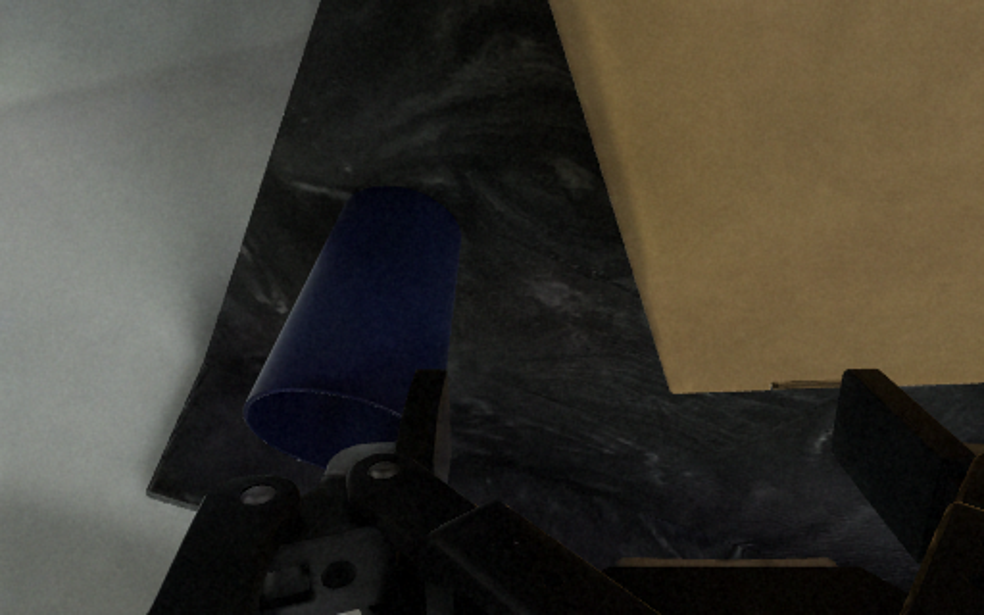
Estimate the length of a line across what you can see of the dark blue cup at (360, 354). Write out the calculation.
Physical size ≈ 13.5 cm
Endpoints: (307, 463), (437, 202)
Apparent size = √((437 - 307)² + (463 - 202)²) = 292 px
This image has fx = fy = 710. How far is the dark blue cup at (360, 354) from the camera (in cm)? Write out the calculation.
Depth = focal length × physical size / apparent size = 710 × 13.5 / 292 = 32.8 cm
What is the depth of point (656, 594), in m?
0.09
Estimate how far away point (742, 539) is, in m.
0.65
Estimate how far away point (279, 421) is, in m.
0.32
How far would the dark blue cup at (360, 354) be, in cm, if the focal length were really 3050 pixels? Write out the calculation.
Depth = focal length × physical size / apparent size = 3050 × 13.5 / 292 = 141.0 cm
